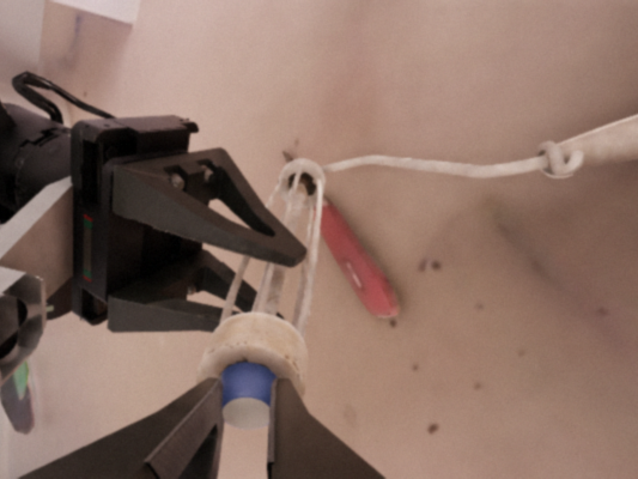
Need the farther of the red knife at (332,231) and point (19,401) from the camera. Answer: Point (19,401)
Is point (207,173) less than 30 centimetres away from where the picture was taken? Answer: Yep
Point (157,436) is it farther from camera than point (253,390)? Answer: Nope
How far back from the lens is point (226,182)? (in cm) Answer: 19.7 centimetres
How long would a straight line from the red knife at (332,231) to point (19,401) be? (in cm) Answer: 184.4 centimetres
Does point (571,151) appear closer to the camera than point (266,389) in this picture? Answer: Nope
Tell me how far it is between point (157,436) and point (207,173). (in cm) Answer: 13.5 centimetres
